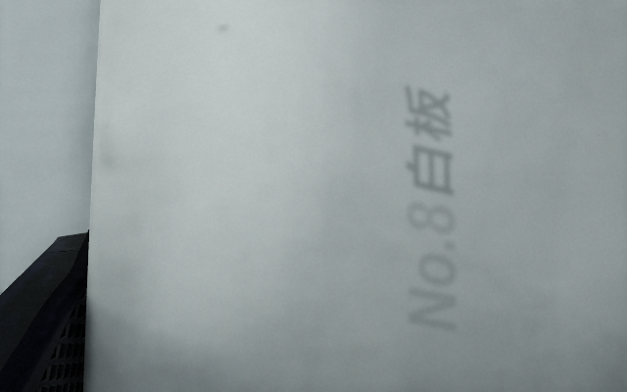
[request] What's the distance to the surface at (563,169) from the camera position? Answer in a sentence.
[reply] That's 2.7 inches.
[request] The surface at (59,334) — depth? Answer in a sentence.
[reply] The depth is 2.4 inches.
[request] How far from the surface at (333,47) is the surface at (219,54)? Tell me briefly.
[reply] Estimated: 0.4 inches.
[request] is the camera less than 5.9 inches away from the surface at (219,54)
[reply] Yes.
